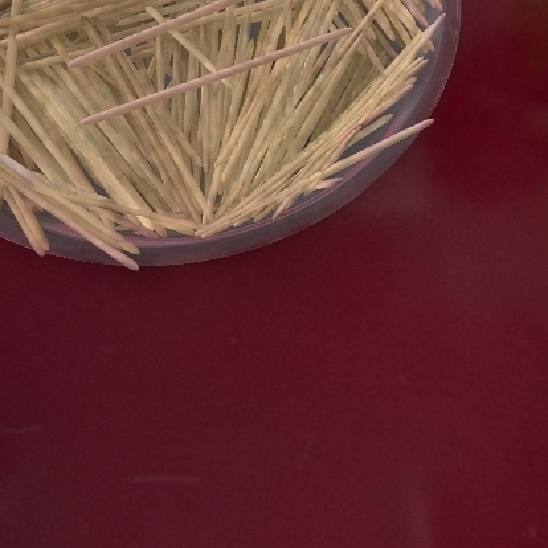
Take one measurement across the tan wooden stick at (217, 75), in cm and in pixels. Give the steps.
Actual span ≈ 6.6 cm
Edge pixels: (79, 124), (353, 28)
Apparent span = √((353 - 79)² + (124 - 28)²) = 290 px
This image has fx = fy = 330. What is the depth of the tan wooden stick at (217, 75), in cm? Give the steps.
Depth = focal length × actual span / apparent span = 330 × 6.6 / 290 = 7.5 cm
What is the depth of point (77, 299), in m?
0.086
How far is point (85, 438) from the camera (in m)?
0.080
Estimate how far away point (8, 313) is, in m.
0.084
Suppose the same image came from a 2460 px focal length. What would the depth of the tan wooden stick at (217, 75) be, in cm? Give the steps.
Depth = focal length × actual span / apparent span = 2460 × 6.6 / 290 = 56.0 cm
